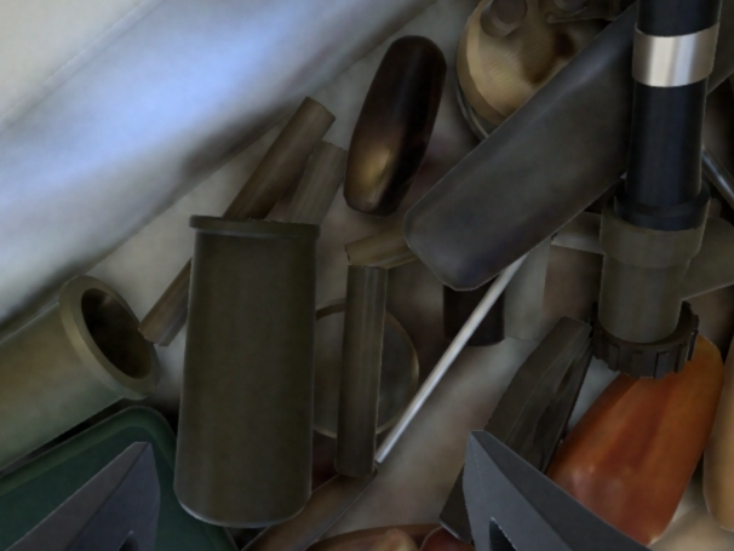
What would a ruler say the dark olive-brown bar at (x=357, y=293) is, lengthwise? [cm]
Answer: It's about 7.7 cm long.
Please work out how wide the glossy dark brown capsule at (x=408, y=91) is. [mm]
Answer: I'd put it at 30 mm.
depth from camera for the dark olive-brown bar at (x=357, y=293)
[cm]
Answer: The depth is 20.8 cm.
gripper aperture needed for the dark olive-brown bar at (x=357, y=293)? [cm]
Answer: It measures about 1.5 cm.
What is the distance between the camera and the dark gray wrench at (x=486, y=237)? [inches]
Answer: Around 7.4 in.
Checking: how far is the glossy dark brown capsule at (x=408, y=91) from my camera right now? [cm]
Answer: 20.8 cm.
